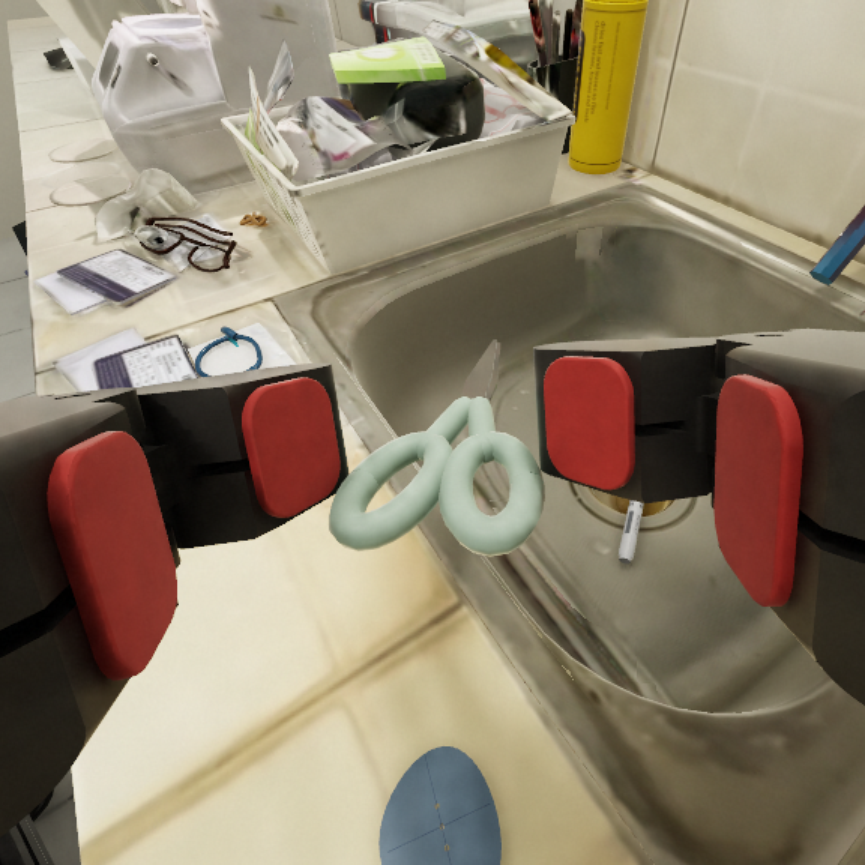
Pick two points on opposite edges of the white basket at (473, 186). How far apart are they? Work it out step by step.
Physical size ≈ 27.6 cm
Opposite edges: (261, 193), (550, 194)
Apparent size = sqrt((550 - 261)^2 + (194 - 193)^2) = 289 px
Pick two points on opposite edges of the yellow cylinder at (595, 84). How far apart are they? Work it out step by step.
Physical size ≈ 6.0 cm
Opposite edges: (575, 82), (633, 89)
Apparent size = sqrt((633 - 575)^2 + (89 - 82)^2) = 58 px
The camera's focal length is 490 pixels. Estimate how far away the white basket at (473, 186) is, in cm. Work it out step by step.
Distance from the camera = focal length * physical size / apparent size = 490 * 27.6 / 289 = 46.8 cm
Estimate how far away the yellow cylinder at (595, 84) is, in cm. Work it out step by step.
Distance from the camera = focal length * physical size / apparent size = 490 * 6.0 / 58 = 50.7 cm
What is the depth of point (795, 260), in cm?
41.9
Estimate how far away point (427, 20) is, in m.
0.558
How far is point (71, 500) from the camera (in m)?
0.060
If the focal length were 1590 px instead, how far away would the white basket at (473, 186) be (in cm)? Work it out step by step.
Distance from the camera = focal length * physical size / apparent size = 1590 * 27.6 / 289 = 151.8 cm
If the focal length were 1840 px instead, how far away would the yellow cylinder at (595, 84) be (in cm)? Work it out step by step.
Distance from the camera = focal length * physical size / apparent size = 1840 * 6.0 / 58 = 190.3 cm
